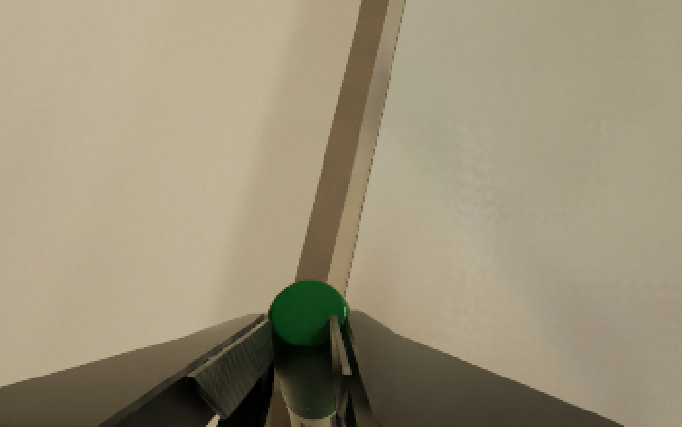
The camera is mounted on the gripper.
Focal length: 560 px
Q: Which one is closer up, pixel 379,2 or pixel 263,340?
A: Pixel 263,340.
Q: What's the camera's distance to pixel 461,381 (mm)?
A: About 58mm.
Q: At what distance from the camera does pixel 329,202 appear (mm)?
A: About 200mm.
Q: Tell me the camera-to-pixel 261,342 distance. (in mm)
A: About 95mm.
